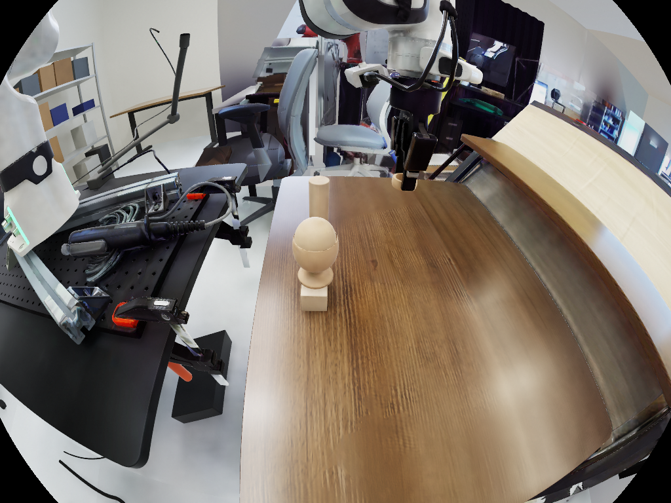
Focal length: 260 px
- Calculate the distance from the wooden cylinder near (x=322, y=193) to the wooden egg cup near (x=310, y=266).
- roughly 0.136 metres
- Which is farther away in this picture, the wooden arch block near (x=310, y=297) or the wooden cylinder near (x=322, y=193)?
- My answer is the wooden cylinder.
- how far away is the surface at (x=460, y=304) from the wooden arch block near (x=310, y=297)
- Looks like 0.196 metres.
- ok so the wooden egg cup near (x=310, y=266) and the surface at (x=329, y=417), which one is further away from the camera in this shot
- Probably the wooden egg cup near (x=310, y=266).
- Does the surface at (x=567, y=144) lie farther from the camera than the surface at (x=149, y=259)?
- yep
